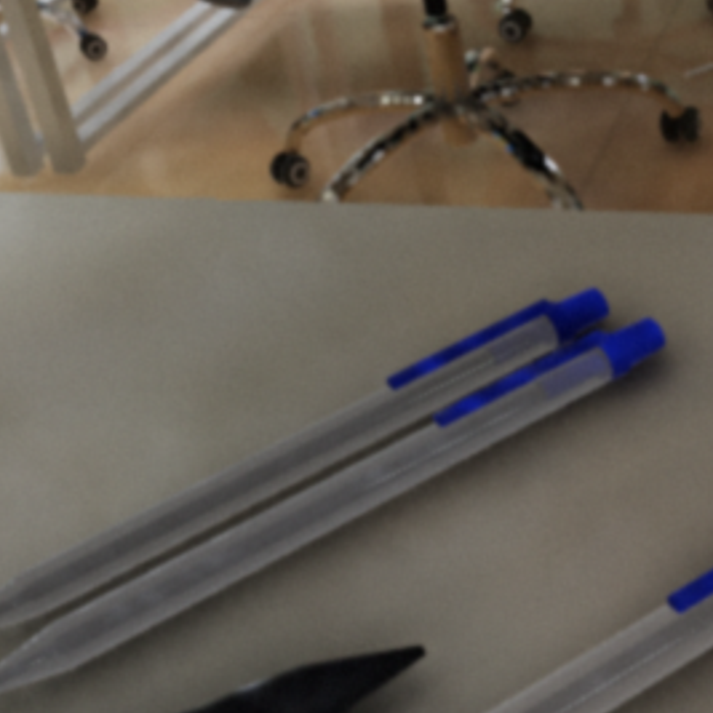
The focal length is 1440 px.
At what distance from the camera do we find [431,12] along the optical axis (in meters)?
1.827

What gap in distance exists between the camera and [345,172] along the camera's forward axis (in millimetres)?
1826

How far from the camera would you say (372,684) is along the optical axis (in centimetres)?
21.7

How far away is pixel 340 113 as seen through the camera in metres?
2.008

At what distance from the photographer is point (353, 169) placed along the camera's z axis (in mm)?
1824

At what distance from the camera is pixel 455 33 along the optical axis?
1.848m

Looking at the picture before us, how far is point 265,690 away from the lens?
0.700ft

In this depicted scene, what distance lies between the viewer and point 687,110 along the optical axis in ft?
6.431

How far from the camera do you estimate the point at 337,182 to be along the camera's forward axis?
5.967 feet
